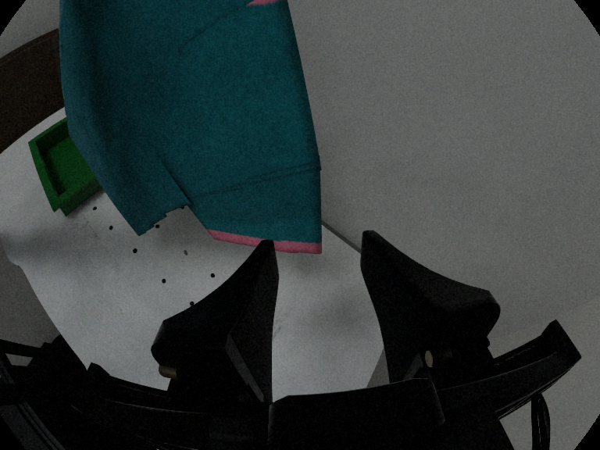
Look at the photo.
Need the closer of the spot at pixel x=137, y=42 and the spot at pixel x=241, y=426 to the camera.
The spot at pixel x=241, y=426
Need the closer of the spot at pixel x=171, y=48 and the spot at pixel x=241, y=398 to the camera.
The spot at pixel x=241, y=398
Need the closer of the spot at pixel x=110, y=137 and the spot at pixel x=485, y=71 to the camera.
The spot at pixel x=110, y=137
Distance from the spot at pixel x=171, y=48 to the spot at pixel x=241, y=398, in inches? No need to be exact.
6 in
Taking depth into account, what's the distance between the spot at pixel x=392, y=133 and the spot at pixel x=485, y=71, in inches? No need to be exact.
8 in
how about the spot at pixel x=392, y=133, is it farther than 30 in from the camera
Reply YES or NO.
NO
What is the distance between the spot at pixel x=110, y=137 and the spot at pixel x=137, y=42, measured point to point, in inches? No need to be exact.
5 in
